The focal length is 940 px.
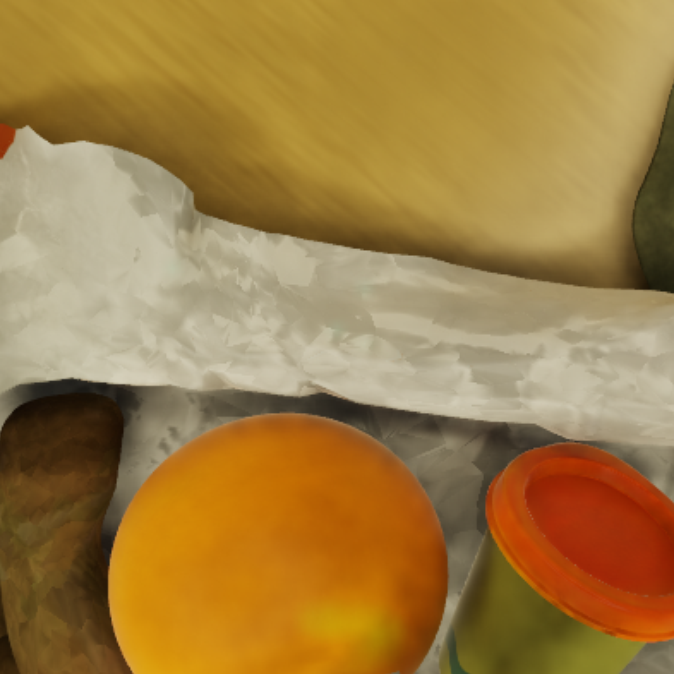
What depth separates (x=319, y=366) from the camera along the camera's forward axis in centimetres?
19.3

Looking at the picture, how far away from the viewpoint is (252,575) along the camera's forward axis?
17.3cm

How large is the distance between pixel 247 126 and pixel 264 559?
0.094 m

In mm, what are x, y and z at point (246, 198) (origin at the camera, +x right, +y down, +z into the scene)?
(-20, -31, 213)

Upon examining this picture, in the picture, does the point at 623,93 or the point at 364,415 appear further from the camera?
the point at 364,415

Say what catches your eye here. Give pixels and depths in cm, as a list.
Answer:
- orange fruit (282, 578): 17.4 cm

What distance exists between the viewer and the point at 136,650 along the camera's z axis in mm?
186

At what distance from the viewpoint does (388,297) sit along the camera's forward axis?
0.654ft

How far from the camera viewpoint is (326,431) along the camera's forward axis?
0.195 metres

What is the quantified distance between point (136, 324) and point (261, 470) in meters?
0.039

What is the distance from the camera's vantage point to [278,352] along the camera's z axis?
0.192m

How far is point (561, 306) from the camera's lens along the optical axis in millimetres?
198

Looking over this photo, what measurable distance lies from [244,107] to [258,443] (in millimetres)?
73

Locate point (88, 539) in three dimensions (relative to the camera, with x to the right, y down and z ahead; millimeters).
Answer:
(-57, 46, 218)

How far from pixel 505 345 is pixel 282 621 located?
7.2 cm

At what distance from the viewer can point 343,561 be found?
6.96 inches
